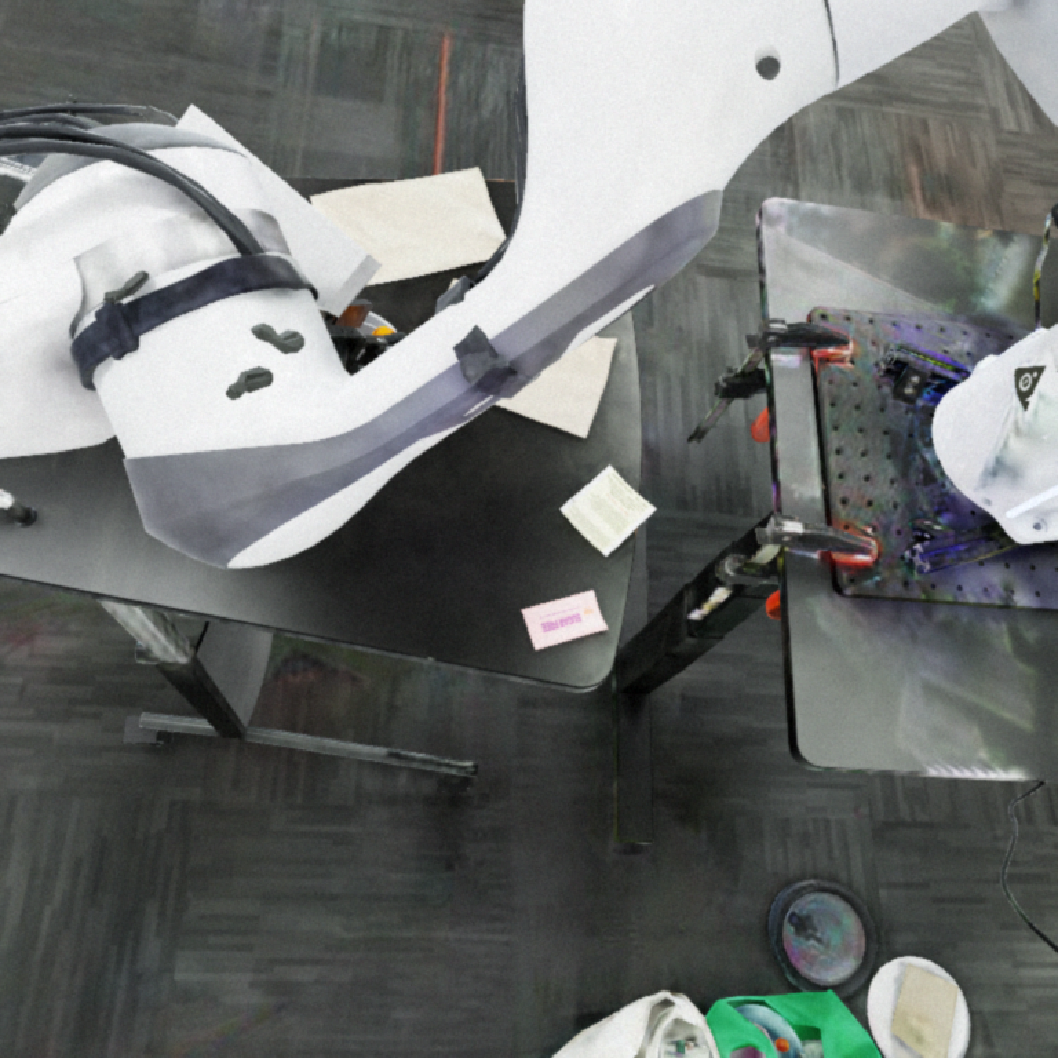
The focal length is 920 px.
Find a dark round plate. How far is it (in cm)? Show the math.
Position in the image: (871, 944)
Endpoints: (767, 926), (877, 946)
Apparent size = √((877 − 767)² + (946 − 926)²) = 112 px
True size ≈ 20.4 cm
Depth = focal length × true size ÷ apparent size = 920 × 20.4 ÷ 112 = 167.6 cm
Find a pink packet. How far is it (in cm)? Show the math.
Position in the image: (562, 627)
Endpoints: (527, 630), (599, 608)
Apparent size = √((599 − 527)² + (630 − 608)²) = 75 px
True size ≈ 6.2 cm
Depth = focal length × true size ÷ apparent size = 920 × 6.2 ÷ 75 = 76.1 cm
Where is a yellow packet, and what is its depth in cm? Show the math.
Position in the image: (621, 510)
Endpoints: (585, 486), (630, 533)
Apparent size = √((630 − 585)² + (533 − 486)²) = 65 px
True size ≈ 5.6 cm
Depth = focal length × true size ÷ apparent size = 920 × 5.6 ÷ 65 = 79.3 cm
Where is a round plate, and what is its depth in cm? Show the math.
Position in the image: (810, 936)
Endpoints: (795, 967), (853, 909)
Apparent size = √((853 − 795)² + (967 − 909)²) = 82 px
True size ≈ 15.1 cm
Depth = focal length × true size ÷ apparent size = 920 × 15.1 ÷ 82 = 169.4 cm
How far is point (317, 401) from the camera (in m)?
0.346
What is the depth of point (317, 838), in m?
1.570
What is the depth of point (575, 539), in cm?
77.3
